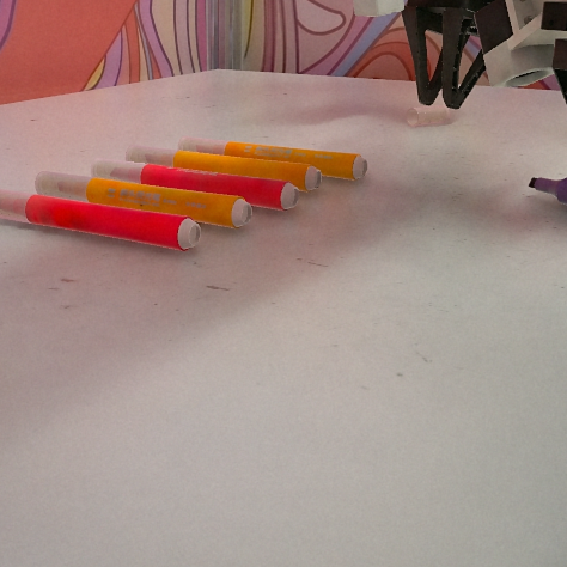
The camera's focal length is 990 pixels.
**Could you check which is nearer to the camera, the pinkish-red pen at column 110, row 223 or pixel column 555, row 35?
[1] the pinkish-red pen at column 110, row 223 [2] pixel column 555, row 35**
[1] the pinkish-red pen at column 110, row 223

**What's the distance from my viewpoint to the translucent pen cap at column 8, row 202?
[1] 50.1 centimeters [2] 104.1 centimeters**
[1] 50.1 centimeters

**what depth is pixel column 230, row 499 at
[1] 24.9 centimeters [2] 15.6 centimeters**
[1] 24.9 centimeters

**When you look at this picture and think about how far things are from the camera, which would you say is nearer, pixel column 65, row 105 or pixel column 499, row 175?
[1] pixel column 65, row 105 [2] pixel column 499, row 175**
[2] pixel column 499, row 175

**Estimate the distance between the camera and pixel column 524, row 347.
[1] 9.9 centimeters [2] 35.3 centimeters [3] 5.3 centimeters [4] 18.7 centimeters**
[2] 35.3 centimeters

**Is pixel column 154, row 178 less than 100 centimeters out from the lens?
[1] Yes [2] No**
[1] Yes

**Range to pixel column 431, row 26?
[1] 158.0 centimeters [2] 299.5 centimeters [3] 83.4 centimeters [4] 44.0 centimeters**
[3] 83.4 centimeters

**Determine the distance from pixel column 499, row 175 to the translucent pen cap at column 8, row 202.
[1] 22.1 centimeters [2] 44.3 centimeters [3] 31.3 centimeters [4] 15.7 centimeters**
[3] 31.3 centimeters

